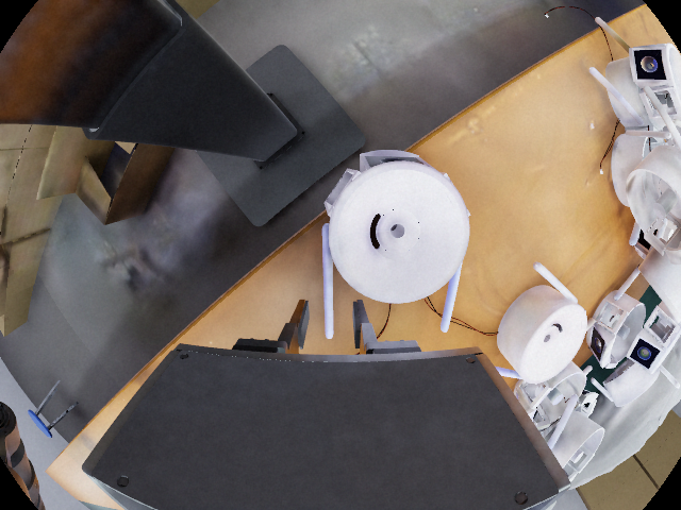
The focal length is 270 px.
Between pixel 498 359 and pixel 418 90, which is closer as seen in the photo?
pixel 498 359

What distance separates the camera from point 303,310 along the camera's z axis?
185mm

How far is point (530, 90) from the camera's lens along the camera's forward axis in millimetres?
185

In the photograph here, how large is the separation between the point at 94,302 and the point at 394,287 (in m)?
1.64

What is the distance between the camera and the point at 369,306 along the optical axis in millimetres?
243

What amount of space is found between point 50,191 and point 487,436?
45.60 inches

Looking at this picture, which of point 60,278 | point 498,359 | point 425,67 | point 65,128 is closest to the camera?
point 498,359

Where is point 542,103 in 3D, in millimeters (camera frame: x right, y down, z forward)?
(199, -150, 188)

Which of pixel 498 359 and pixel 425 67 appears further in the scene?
pixel 425 67

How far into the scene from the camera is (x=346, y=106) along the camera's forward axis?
0.83m

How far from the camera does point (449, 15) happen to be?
2.334 feet

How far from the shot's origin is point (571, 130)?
0.19 meters

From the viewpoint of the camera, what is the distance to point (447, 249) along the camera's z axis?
0.18m

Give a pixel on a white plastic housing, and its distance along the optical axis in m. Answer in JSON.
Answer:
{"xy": [407, 237], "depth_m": 0.190}

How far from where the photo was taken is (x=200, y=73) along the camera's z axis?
23.0 centimetres

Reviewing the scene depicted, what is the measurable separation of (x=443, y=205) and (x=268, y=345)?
13.8cm

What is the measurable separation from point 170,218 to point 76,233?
692 millimetres

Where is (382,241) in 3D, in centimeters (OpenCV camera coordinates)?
(2.9, -0.9, 19.0)
